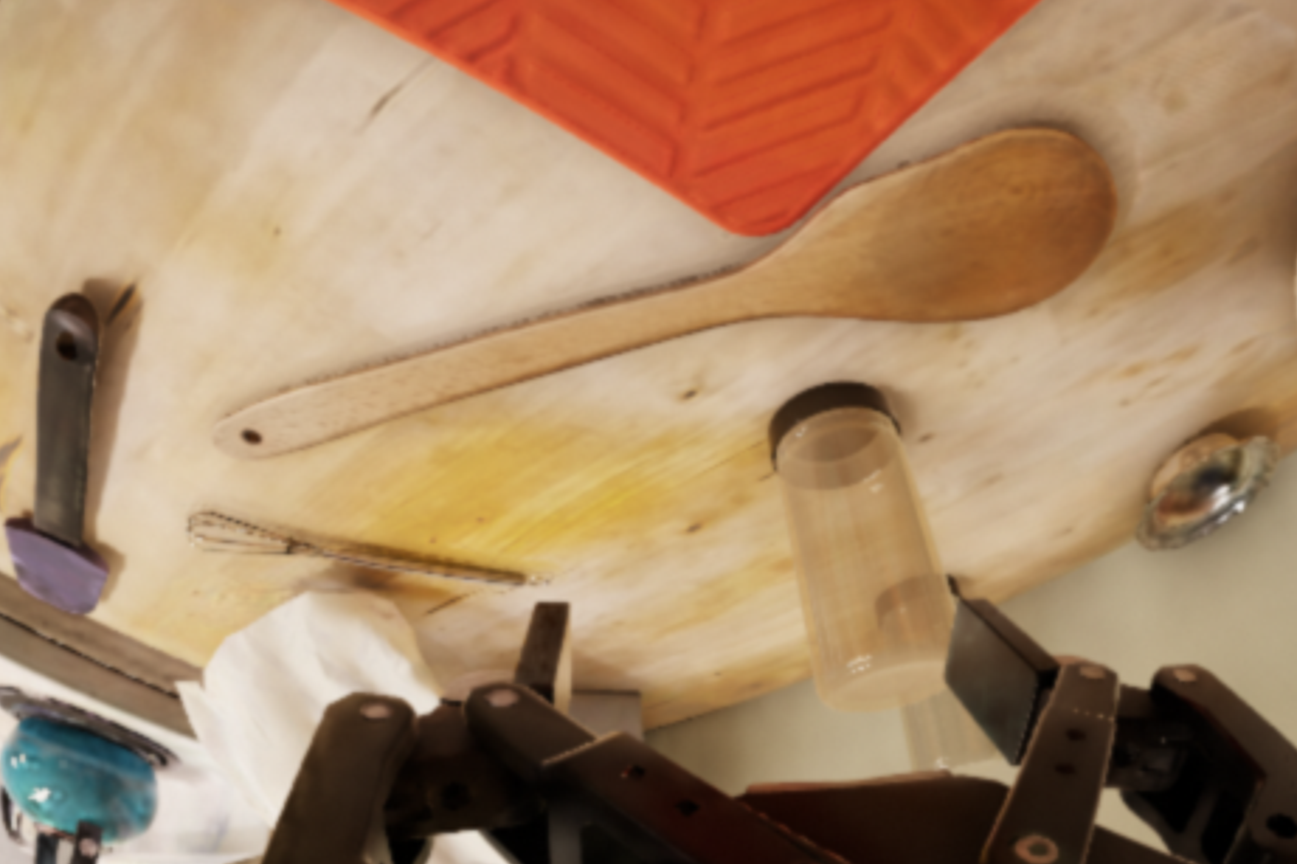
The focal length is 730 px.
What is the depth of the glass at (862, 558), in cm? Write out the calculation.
Real span ≈ 4.5 cm
Edges: (796, 571), (936, 545)
Apparent span = sqrt((936 - 796)^2 + (571 - 545)^2) = 142 px
Distance = focal length * real span / apparent span = 730 * 4.5 / 142 = 23.1 cm
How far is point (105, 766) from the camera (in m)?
0.541
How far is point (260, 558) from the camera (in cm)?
32.3
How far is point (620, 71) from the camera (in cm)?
16.1
